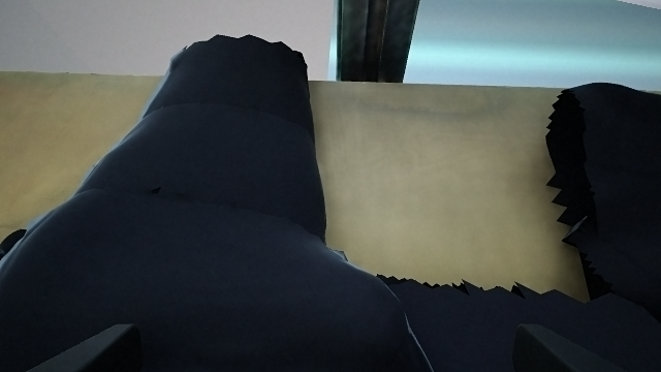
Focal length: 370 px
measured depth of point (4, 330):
11 centimeters
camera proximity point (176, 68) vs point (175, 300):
point (175, 300)
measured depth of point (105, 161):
18 centimeters
